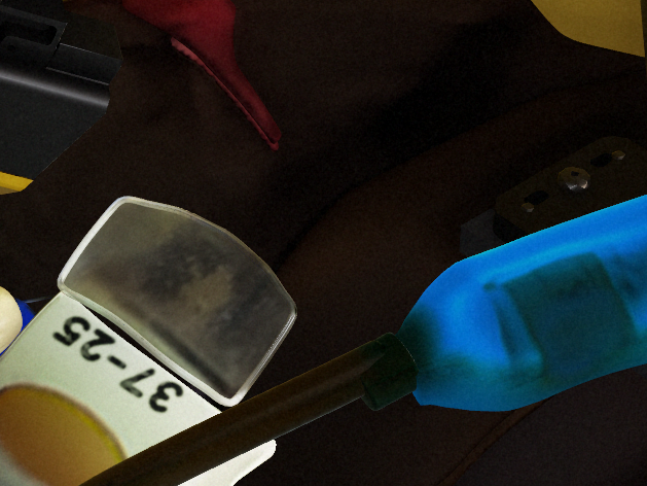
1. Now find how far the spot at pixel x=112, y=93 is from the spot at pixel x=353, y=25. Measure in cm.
12.4
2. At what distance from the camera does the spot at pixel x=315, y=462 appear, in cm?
103.0
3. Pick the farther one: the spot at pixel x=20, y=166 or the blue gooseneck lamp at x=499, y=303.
spot at pixel x=20, y=166
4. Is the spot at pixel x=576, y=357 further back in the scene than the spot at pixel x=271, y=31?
no
